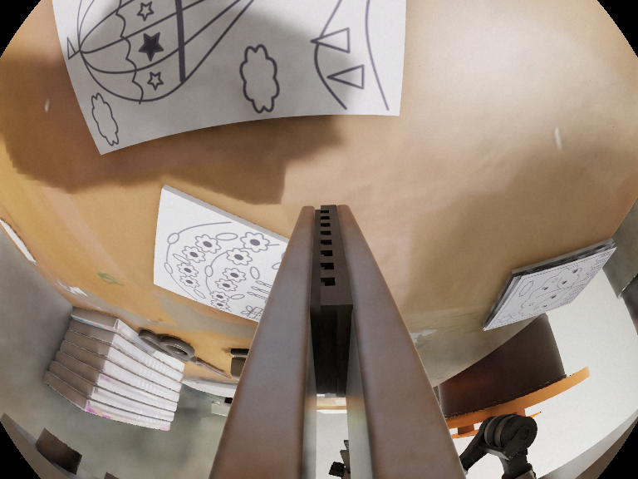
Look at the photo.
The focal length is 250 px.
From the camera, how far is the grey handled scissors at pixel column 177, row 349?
269 millimeters
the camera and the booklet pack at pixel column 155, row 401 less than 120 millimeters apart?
no
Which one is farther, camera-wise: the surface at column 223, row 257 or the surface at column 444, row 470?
the surface at column 223, row 257
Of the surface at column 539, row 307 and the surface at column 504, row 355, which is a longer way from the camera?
the surface at column 504, row 355
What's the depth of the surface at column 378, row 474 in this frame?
12 millimeters
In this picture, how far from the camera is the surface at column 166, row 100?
64 millimeters
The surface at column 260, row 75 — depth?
61 millimeters
